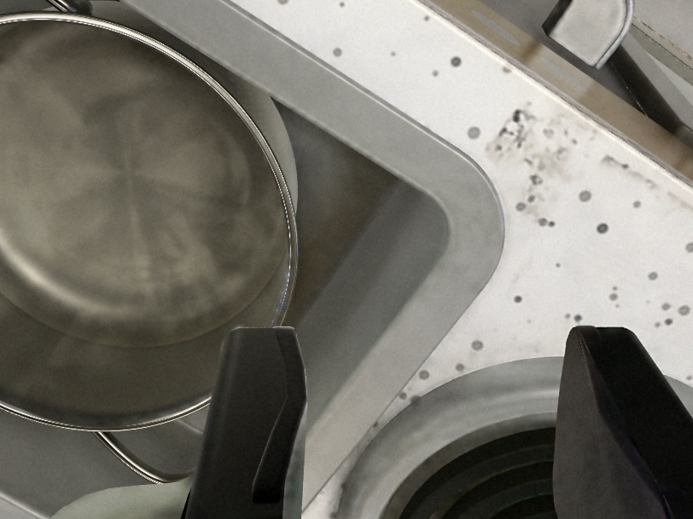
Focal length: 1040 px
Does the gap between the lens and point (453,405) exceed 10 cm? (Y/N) Y.
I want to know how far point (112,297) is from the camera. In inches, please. Somewhere near 14.5 in.
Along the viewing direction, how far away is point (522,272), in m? 0.283 m, roughly.
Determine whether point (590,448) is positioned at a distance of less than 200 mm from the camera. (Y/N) Y.
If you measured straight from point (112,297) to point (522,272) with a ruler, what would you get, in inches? approx 6.2 in
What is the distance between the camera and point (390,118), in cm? I'd say 26.6 cm.
